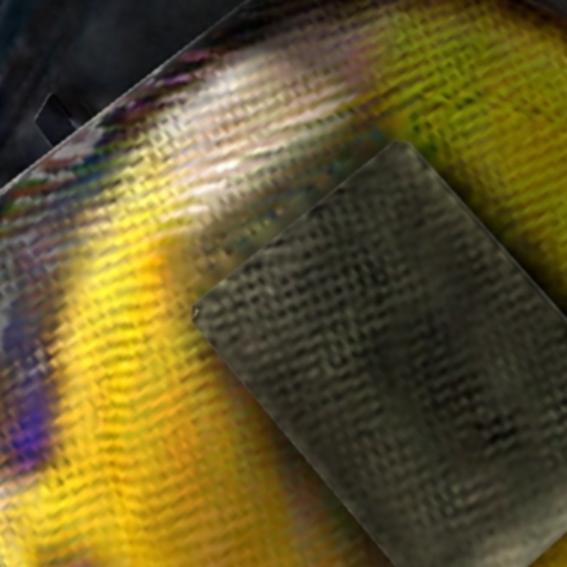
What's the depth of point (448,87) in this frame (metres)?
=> ~0.069 m
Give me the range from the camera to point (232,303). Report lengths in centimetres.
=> ~6.2 cm
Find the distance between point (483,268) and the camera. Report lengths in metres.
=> ~0.062 m
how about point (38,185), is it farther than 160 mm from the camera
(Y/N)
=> N
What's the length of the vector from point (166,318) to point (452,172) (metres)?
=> ~0.024 m
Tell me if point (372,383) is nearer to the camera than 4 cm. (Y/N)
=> N
